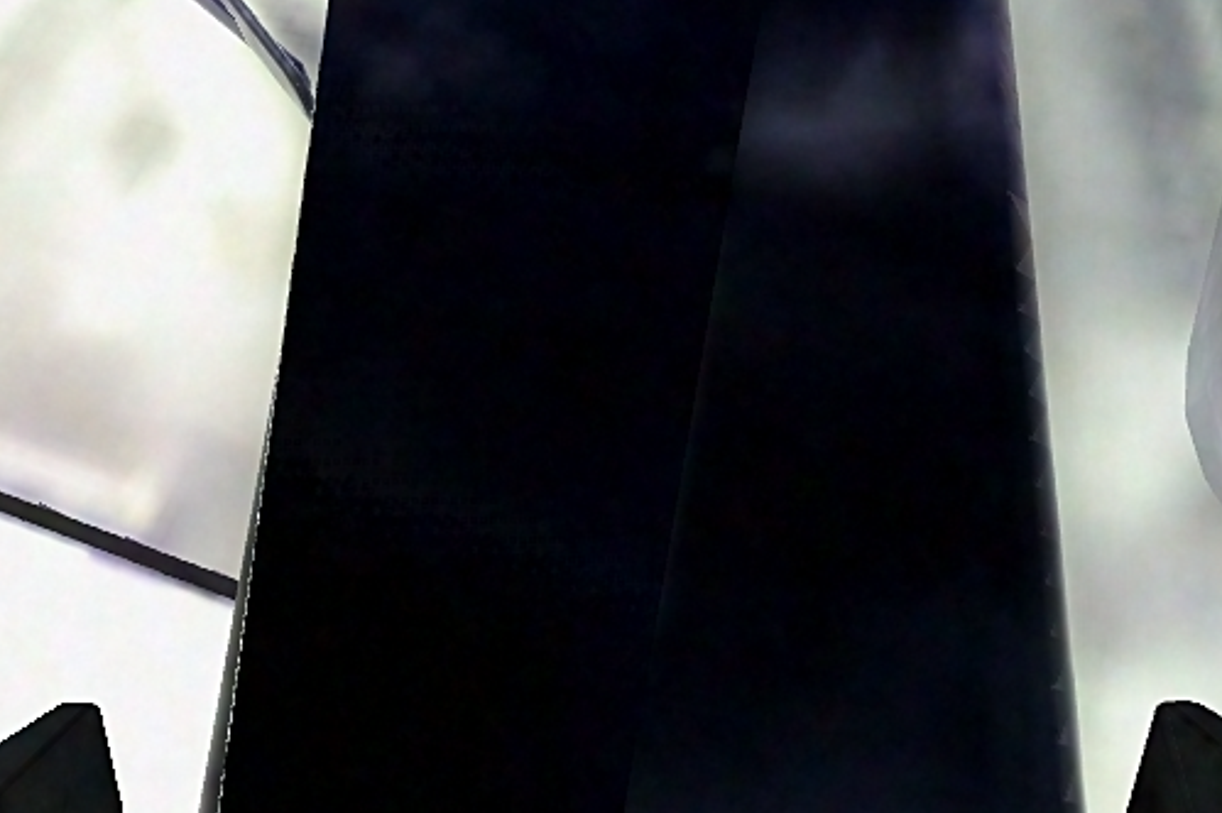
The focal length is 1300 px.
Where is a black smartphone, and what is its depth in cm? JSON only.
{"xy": [704, 598], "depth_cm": 13.3}
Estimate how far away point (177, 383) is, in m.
0.162
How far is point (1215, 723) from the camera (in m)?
0.097
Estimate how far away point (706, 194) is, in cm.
15.4
